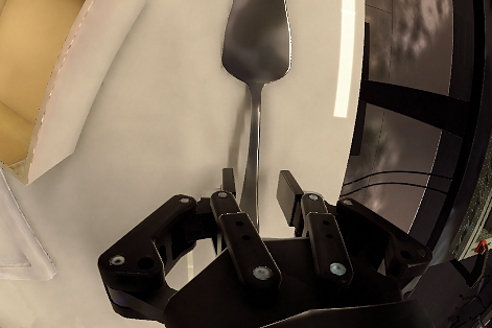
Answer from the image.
The approach-axis offset between the TCP and pixel x=465, y=160 is 11.5 cm.
The approach-axis offset between the TCP and the small cream box at x=66, y=13 is 1.4 cm.
The approach-axis offset between the TCP and the steel cake server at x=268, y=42 is 1.6 cm.
In the gripper's frame, the steel cake server sits relative to its pointing line, up or down, at 9.3 cm up.
The gripper is lined up with the small cream box at x=66, y=13 once it moves 13.5 cm to the left and 12.6 cm up.
To center on pixel x=465, y=160, the arm must translate right.
